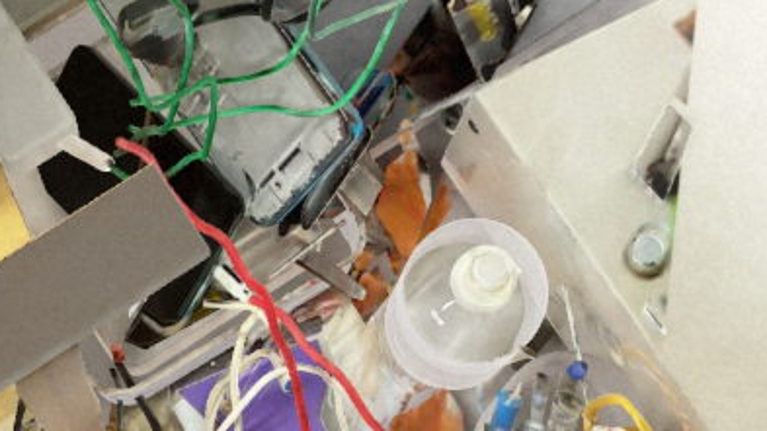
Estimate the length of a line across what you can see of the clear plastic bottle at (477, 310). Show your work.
Actual span ≈ 6.5 cm
Edge pixels: (402, 273), (532, 338)
Span in the image = √((532 - 402)² + (338 - 273)²) = 145 px
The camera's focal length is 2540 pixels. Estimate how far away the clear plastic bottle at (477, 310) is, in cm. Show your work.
Depth = focal length · actual span / span in the image = 2540 · 6.5 / 145 = 113.9 cm
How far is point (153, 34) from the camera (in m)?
1.04
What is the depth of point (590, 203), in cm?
113.1
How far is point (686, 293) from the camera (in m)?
1.12
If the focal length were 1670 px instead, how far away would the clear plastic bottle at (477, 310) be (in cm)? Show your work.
Depth = focal length · actual span / span in the image = 1670 · 6.5 / 145 = 74.9 cm
